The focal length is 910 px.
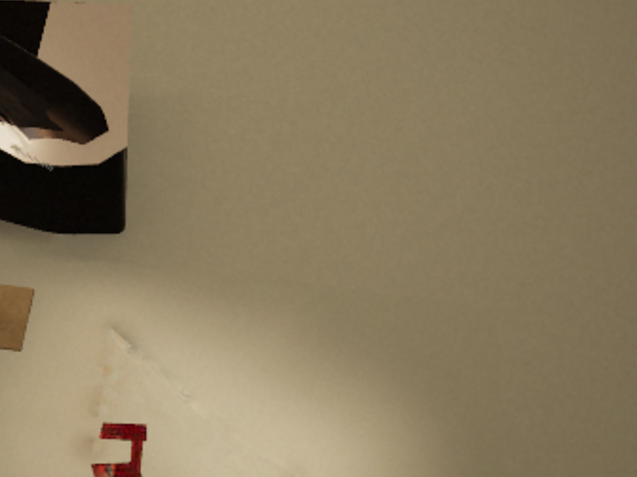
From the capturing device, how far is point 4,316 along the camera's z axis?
2.439 m

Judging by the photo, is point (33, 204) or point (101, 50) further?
point (33, 204)

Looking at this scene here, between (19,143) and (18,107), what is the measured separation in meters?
0.090

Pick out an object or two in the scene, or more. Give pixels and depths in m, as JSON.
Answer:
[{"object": "bin", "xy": [54, 187], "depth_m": 2.353}]

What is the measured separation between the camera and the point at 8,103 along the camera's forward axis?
2.146m

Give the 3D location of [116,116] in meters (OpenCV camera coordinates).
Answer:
(-0.510, -0.303, 2.224)

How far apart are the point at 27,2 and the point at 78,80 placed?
28.7cm

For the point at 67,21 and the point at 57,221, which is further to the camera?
the point at 57,221

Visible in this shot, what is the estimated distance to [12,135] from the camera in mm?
2149

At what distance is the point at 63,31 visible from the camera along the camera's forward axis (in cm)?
230.3

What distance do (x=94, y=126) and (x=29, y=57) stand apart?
0.258 metres

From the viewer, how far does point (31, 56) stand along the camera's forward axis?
7.335 feet

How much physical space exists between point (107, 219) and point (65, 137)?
41.9 centimetres

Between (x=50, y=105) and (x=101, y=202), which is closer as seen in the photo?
(x=50, y=105)

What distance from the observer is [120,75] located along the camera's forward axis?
7.472 feet

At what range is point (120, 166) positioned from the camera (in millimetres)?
2305

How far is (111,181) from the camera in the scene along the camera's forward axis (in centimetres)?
235.3

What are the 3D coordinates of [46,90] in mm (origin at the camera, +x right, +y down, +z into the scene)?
(-679, -366, 2187)
